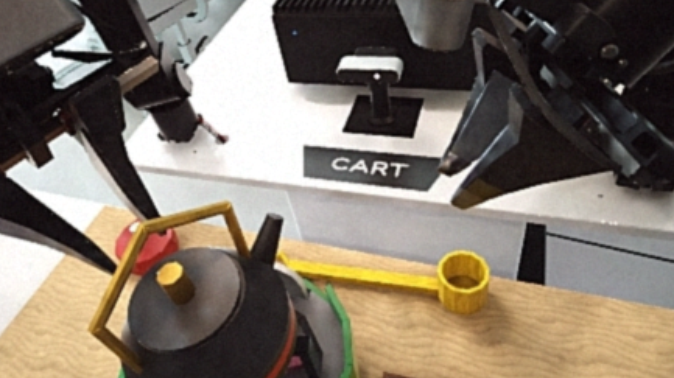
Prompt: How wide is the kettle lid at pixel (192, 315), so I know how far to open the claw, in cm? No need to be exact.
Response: around 6 centimetres

